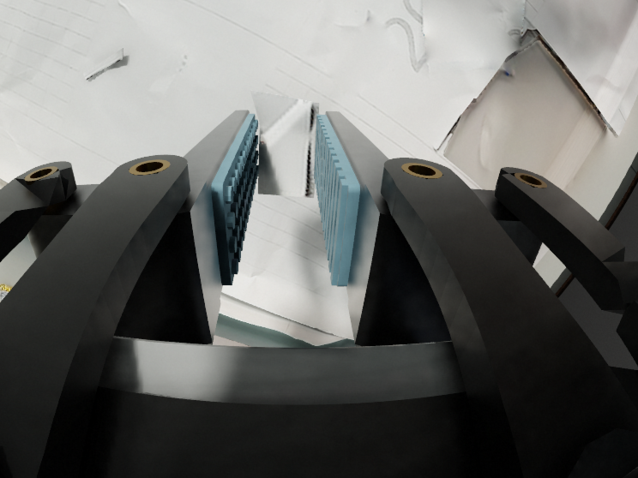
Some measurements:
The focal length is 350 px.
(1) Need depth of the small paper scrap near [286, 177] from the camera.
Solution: The depth is 0.117 meters.
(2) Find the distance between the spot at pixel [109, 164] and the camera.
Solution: Depth: 0.168 meters.
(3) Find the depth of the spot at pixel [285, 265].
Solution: About 0.214 meters.
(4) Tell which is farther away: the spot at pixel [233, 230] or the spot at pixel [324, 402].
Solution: That would be the spot at pixel [233, 230].
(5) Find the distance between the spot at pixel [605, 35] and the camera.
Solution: About 0.146 meters from the camera.
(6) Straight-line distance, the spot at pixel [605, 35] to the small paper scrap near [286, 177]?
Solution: It's about 0.237 meters.
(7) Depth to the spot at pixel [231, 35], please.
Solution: Its depth is about 0.146 meters.
